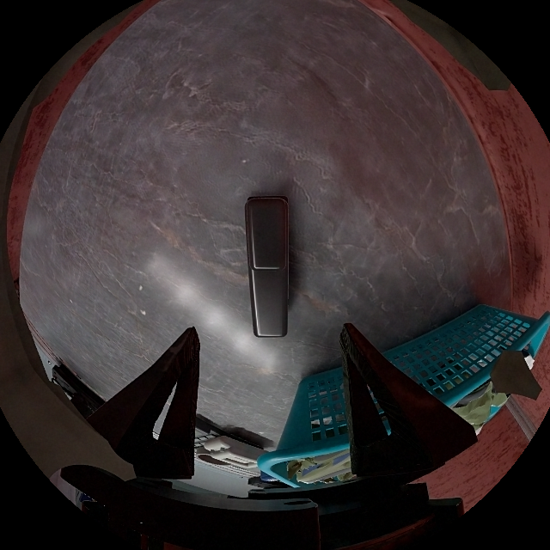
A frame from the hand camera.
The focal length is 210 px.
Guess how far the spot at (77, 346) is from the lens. around 21.8 cm
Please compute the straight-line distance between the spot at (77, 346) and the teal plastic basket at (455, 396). around 46.6 cm
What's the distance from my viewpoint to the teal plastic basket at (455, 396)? around 9.3 cm
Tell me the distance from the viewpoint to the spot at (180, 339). around 8.6 cm
